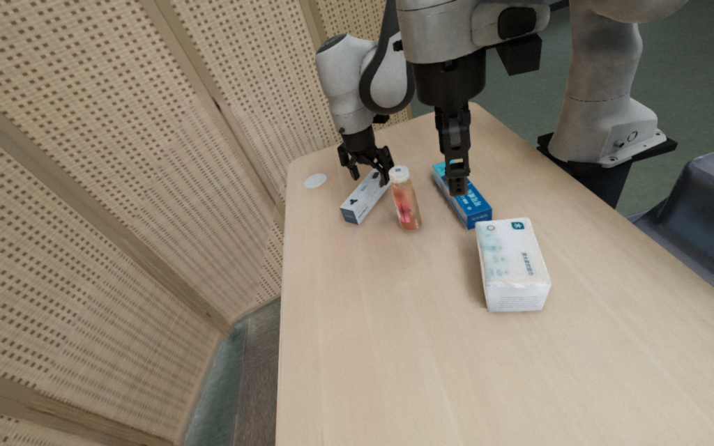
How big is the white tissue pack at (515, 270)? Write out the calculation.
Real size ≈ 16.0 cm
Edge pixels: (508, 218), (521, 311)
Size in the image = √((521 − 508)² + (311 − 218)²) = 94 px
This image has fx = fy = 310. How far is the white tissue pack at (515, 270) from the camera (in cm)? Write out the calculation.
Distance from the camera = focal length × real size / size in the image = 310 × 16.0 / 94 = 52.8 cm
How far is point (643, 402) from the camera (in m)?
0.39
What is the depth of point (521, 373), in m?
0.45
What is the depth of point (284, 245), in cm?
80.0
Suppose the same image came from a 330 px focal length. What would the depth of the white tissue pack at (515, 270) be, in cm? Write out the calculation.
Distance from the camera = focal length × real size / size in the image = 330 × 16.0 / 94 = 56.2 cm
